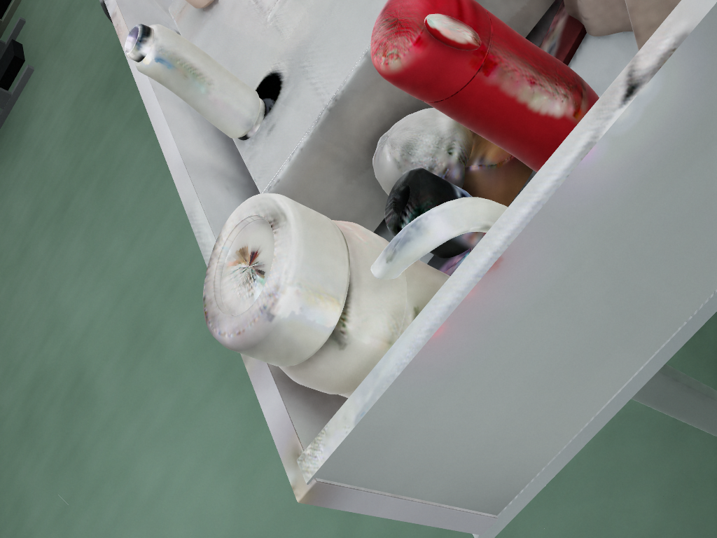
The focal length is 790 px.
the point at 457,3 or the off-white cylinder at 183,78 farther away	the off-white cylinder at 183,78
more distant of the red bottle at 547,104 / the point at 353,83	the point at 353,83
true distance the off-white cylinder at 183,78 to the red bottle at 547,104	27.1 centimeters
